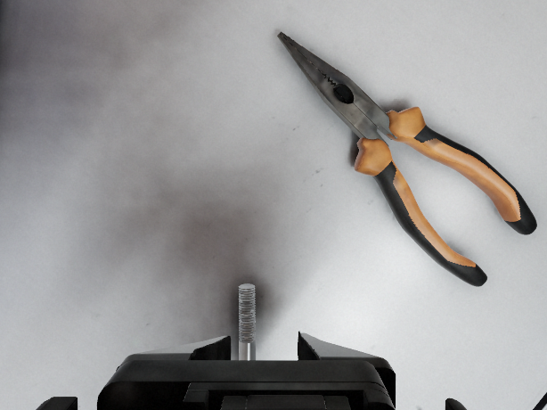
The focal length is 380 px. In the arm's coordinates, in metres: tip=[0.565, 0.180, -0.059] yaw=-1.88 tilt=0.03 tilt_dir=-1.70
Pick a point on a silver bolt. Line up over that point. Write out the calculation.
Silver bolt: pixel (249, 320)
Where the gripper would land: (262, 327)
Offset right in the image: about -0.007 m
Offset up in the image: about 0.007 m
Image right, in the arm's axes = (cos(yaw), sin(yaw)) = (cos(-1.88), sin(-1.88)) = (-0.304, -0.953)
Image up, in the arm's axes = (-sin(yaw), cos(yaw)) = (0.953, -0.304)
Move = offset right * image right + offset up * image up = -0.007 * (-0.304, -0.953) + 0.007 * (0.953, -0.304) = (0.009, 0.005) m
New position = tip + move = (0.565, 0.180) + (0.009, 0.005) = (0.574, 0.185) m
Distance to move = sqrt(0.009^2 + 0.005^2) = 0.010 m
Lined up already (within 0.02 m)? 0.010 < 0.02, so yes
